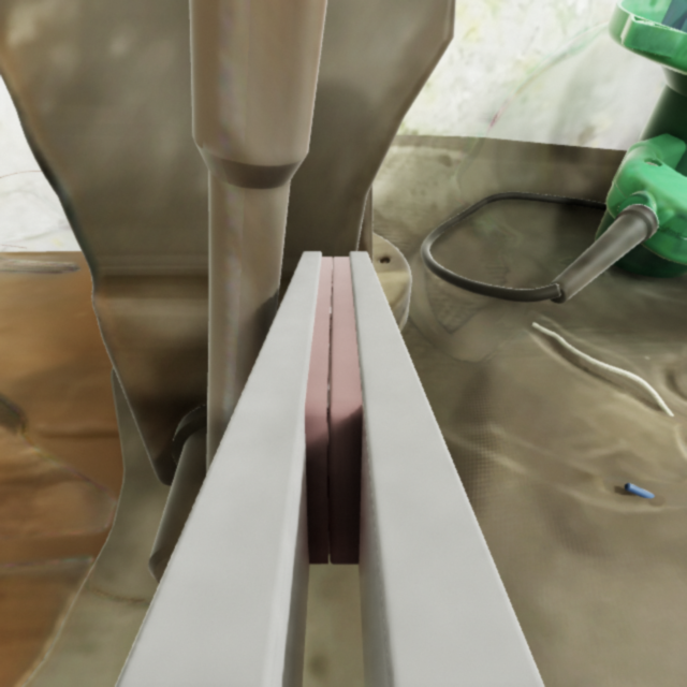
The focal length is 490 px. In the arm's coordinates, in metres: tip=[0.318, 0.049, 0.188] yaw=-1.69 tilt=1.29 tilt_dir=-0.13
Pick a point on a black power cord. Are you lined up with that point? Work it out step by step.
Black power cord: at (517, 294)
Where the gripper would land if lowered vertically: (330, 577)
Gap right in the picture: about 0.081 m
Gap up in the picture: about 0.099 m
Picture right, in the arm's axes = (cos(yaw), sin(yaw)) = (cos(-1.69), sin(-1.69)) = (-0.119, -0.993)
Picture up, in the arm's axes = (-sin(yaw), cos(yaw)) = (0.993, -0.119)
Move = gap right * picture right + gap up * picture up = 0.081 * (-0.119, -0.993) + 0.099 * (0.993, -0.119) = (0.089, -0.092) m
New position = tip + move = (0.318, 0.049) + (0.089, -0.092) = (0.407, -0.043) m
Length of the move = sqrt(0.089^2 + (-0.092)^2) = 0.128 m
Lined up (within 0.02 m)? 0.128 >= 0.02, so no
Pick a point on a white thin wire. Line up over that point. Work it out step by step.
White thin wire: at (651, 392)
Where the gripper would land if lowered vertically: (330, 577)
Gap right in the picture: about 0.161 m
Gap up in the picture: about 0.094 m
Picture right, in the arm's axes = (cos(yaw), sin(yaw)) = (cos(-1.69), sin(-1.69)) = (-0.119, -0.993)
Picture up, in the arm's axes = (-sin(yaw), cos(yaw)) = (0.993, -0.119)
Move = gap right * picture right + gap up * picture up = 0.161 * (-0.119, -0.993) + 0.094 * (0.993, -0.119) = (0.074, -0.171) m
New position = tip + move = (0.318, 0.049) + (0.074, -0.171) = (0.392, -0.122) m
Length of the move = sqrt(0.074^2 + (-0.171)^2) = 0.186 m
Lined up before the move (within 0.02 m)? 0.186 >= 0.02, so no
